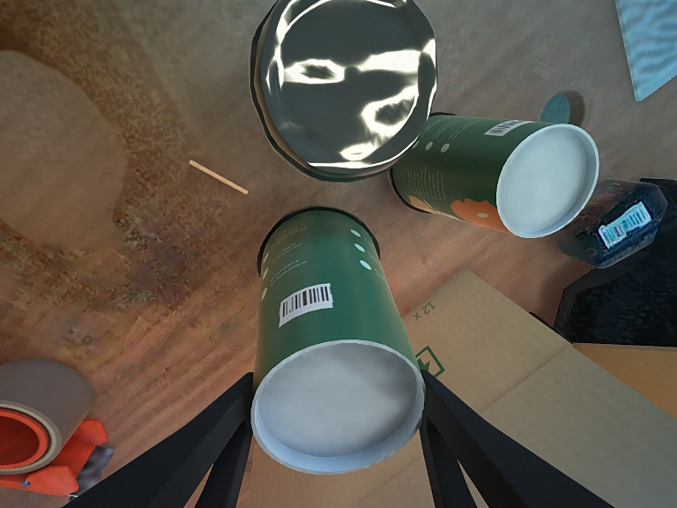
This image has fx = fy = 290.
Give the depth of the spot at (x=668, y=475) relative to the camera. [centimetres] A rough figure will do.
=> It's roughly 13 cm from the lens.
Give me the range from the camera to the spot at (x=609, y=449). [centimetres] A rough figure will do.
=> Roughly 15 cm from the viewpoint.
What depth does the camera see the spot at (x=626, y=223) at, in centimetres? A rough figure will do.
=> I'd say 28 cm.
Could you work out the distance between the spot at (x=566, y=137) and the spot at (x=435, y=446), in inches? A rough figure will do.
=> My estimate is 6 in.
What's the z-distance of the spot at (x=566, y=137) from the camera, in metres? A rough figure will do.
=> Estimated at 0.14 m.
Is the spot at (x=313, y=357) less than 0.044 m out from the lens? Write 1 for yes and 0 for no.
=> 0
